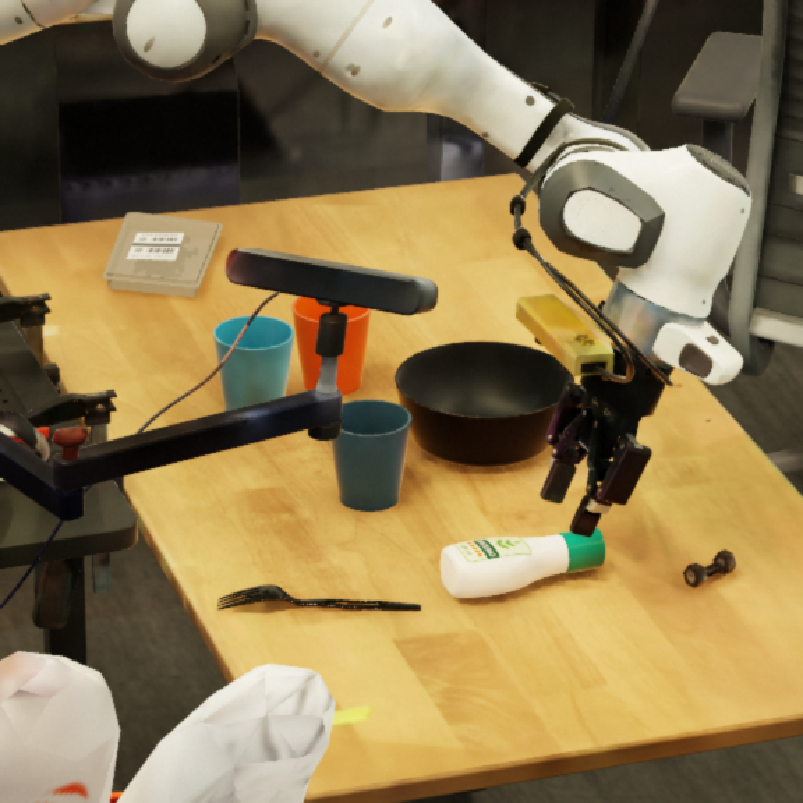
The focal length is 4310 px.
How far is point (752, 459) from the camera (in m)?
4.10
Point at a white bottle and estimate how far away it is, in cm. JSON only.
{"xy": [524, 562], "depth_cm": 382.1}
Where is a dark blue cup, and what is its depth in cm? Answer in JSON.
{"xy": [378, 427], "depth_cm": 399.9}
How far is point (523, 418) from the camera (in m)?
4.02
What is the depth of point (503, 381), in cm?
416.1
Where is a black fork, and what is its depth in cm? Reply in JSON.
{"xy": [268, 589], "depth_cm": 379.3}
